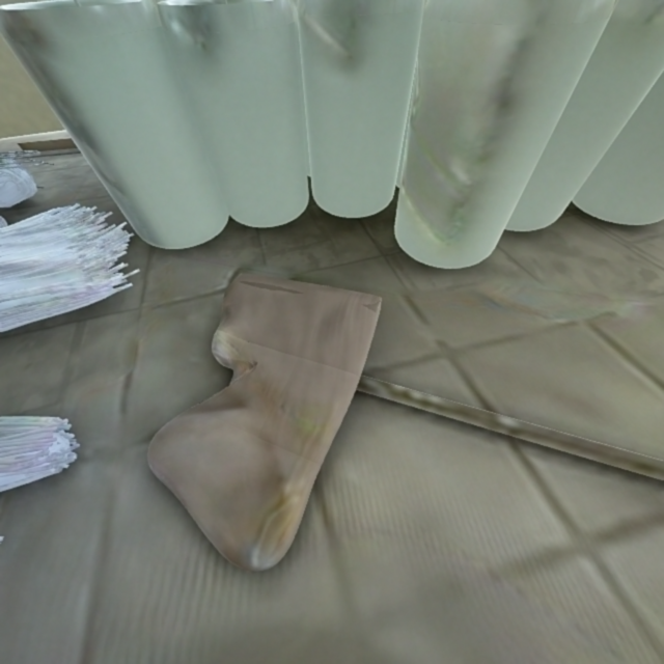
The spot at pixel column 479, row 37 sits 10.7cm from the camera.
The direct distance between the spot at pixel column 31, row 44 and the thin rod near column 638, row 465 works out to 32.6cm.
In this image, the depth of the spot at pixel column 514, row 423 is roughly 12.3cm.
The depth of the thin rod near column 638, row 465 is 11.2cm.
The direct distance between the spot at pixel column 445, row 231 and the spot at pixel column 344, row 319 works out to 9.3cm.
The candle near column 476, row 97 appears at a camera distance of 12.0cm.
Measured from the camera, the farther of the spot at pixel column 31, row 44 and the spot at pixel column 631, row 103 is the spot at pixel column 631, row 103.
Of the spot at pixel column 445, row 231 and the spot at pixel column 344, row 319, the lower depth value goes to the spot at pixel column 344, row 319.
